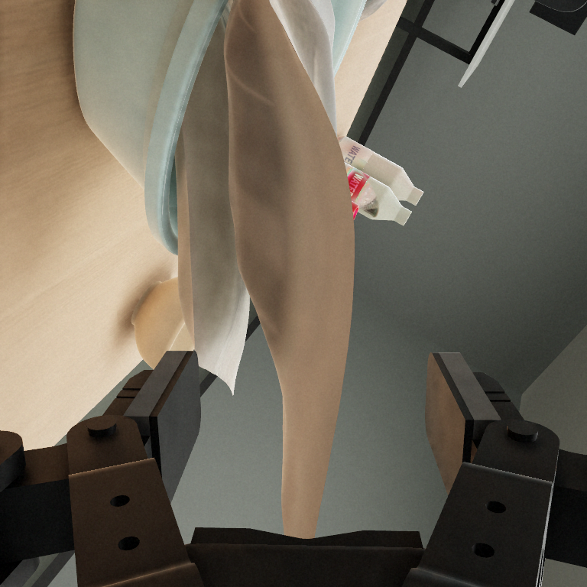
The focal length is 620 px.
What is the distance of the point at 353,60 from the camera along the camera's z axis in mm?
839

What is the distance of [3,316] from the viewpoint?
366mm

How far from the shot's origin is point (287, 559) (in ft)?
0.259

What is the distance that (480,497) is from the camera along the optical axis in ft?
0.266

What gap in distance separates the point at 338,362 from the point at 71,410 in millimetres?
451

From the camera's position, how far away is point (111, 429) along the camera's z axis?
10.8cm

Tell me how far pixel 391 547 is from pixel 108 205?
37.0cm

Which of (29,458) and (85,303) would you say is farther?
(85,303)

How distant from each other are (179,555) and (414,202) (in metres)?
0.992

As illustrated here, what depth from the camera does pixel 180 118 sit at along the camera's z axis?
238 millimetres

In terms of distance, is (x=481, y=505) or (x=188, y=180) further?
(x=188, y=180)

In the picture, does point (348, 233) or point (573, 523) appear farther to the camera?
point (348, 233)

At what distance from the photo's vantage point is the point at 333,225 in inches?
7.48

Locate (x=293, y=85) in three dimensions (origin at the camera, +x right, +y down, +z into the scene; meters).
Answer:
(0.000, -0.063, 0.189)

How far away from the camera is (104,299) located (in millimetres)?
492

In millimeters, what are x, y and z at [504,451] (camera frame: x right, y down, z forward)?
(34, 26, 101)

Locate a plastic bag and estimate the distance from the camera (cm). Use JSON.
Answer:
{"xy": [308, 217], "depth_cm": 20.1}

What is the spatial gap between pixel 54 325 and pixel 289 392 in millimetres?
284
